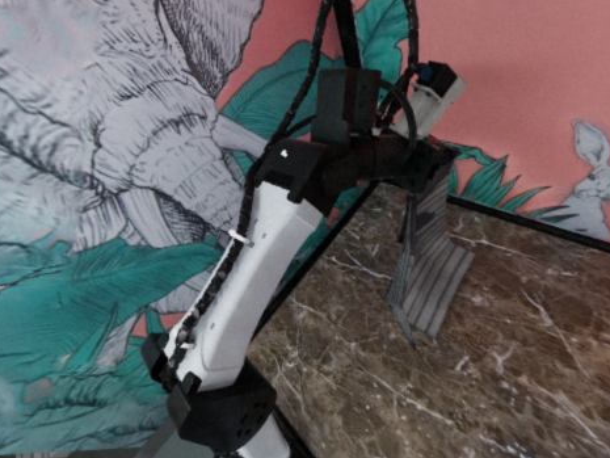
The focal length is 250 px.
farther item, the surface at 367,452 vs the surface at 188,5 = surface at 367,452
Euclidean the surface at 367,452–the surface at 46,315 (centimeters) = 61
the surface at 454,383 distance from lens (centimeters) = 53
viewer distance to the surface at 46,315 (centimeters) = 42
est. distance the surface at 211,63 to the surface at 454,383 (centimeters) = 76
